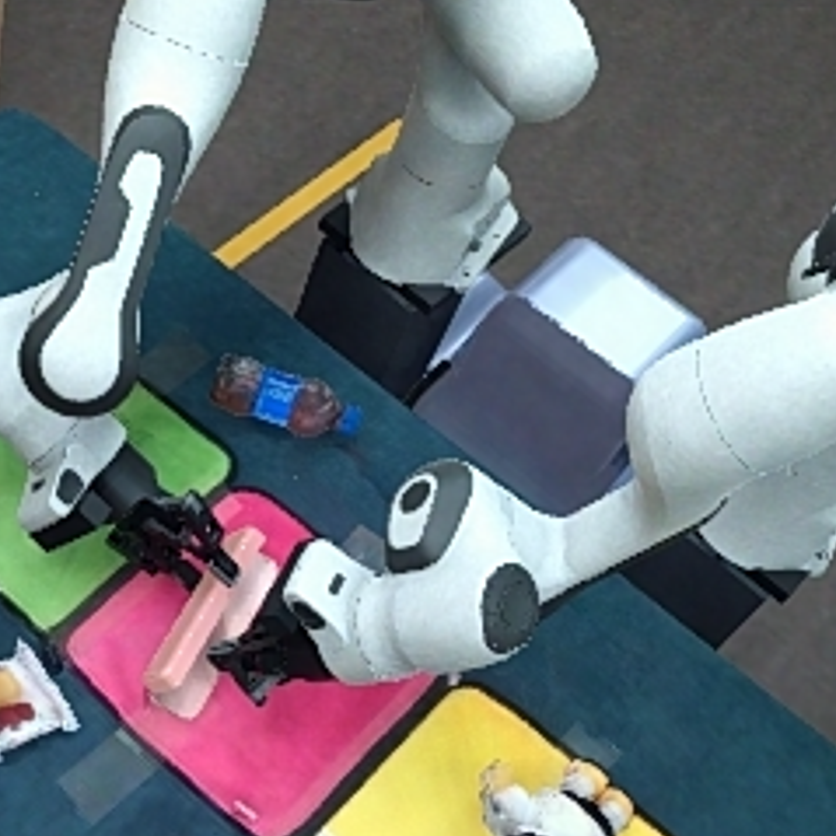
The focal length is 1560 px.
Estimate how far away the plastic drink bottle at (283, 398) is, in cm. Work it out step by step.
Real size ≈ 13.9 cm
Endpoints: (215, 377), (342, 417)
Apparent size = √((342 − 215)² + (417 − 377)²) = 133 px
Depth = focal length × real size / apparent size = 1560 × 13.9 / 133 = 163.0 cm
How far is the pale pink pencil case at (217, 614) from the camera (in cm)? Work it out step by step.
Real size ≈ 20.0 cm
Endpoints: (161, 709), (265, 536)
Apparent size = √((265 − 161)² + (709 − 536)²) = 202 px
Depth = focal length × real size / apparent size = 1560 × 20.0 / 202 = 154.5 cm
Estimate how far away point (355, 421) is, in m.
1.622
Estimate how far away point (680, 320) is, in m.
1.807
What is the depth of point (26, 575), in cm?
150.0
